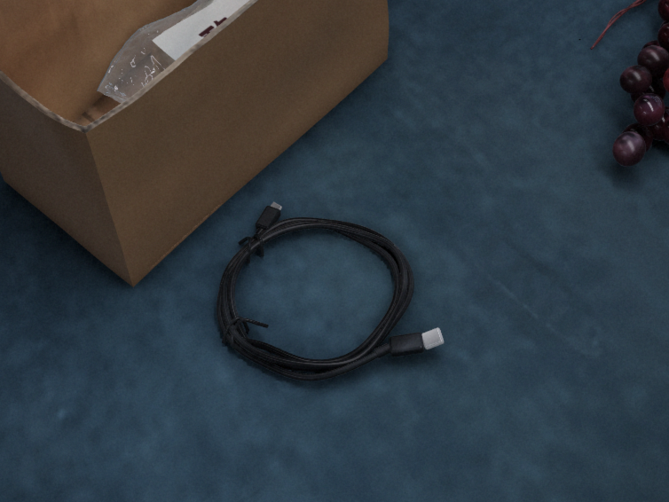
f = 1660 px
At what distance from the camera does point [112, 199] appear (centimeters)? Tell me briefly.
92 centimeters.
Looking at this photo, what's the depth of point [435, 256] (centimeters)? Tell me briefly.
Roughly 99 centimeters.
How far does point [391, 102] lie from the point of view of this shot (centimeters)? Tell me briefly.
Maybe 106 centimeters.
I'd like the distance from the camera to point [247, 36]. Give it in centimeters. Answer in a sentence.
It's about 92 centimeters away.
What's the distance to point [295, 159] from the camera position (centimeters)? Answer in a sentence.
The depth is 104 centimeters.
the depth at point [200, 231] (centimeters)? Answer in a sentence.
It's about 101 centimeters away.
